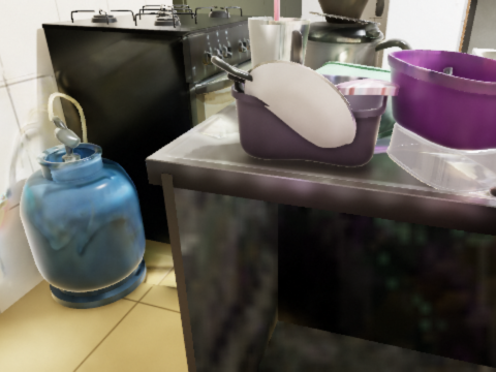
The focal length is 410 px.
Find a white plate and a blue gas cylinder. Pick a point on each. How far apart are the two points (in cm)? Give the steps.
White plate: pixel (315, 101), depth ≈ 43.4 cm
Blue gas cylinder: pixel (95, 249), depth ≈ 129.0 cm
Offset in the image plane ≈ 70.8 cm
Depth offset = 129.0 − 43.4 = 85.6 cm
Straight-line distance = √(offset in the image plane² + depth offset²) = √(70.8² + 85.6²) = 111.1 cm
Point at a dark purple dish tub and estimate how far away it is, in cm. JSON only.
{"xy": [257, 132], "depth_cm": 49.8}
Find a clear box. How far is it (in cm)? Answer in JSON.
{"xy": [477, 176], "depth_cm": 44.6}
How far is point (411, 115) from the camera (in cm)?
47.1
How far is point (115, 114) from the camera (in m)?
1.414
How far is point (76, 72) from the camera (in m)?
1.386
